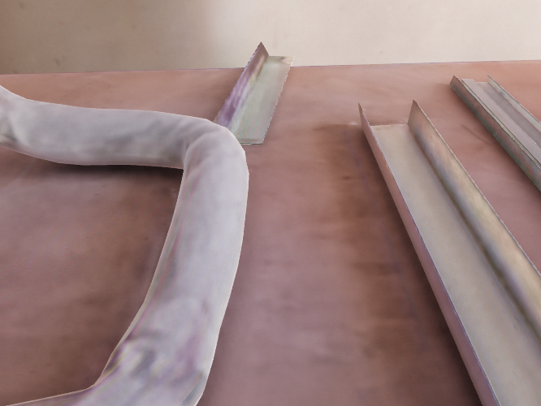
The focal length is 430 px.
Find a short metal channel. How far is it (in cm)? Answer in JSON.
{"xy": [257, 79], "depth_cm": 44.1}
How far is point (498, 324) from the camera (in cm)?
20.1
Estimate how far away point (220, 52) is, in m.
1.067
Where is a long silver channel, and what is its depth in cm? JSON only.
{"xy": [510, 329], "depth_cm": 19.9}
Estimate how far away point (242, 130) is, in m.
0.354
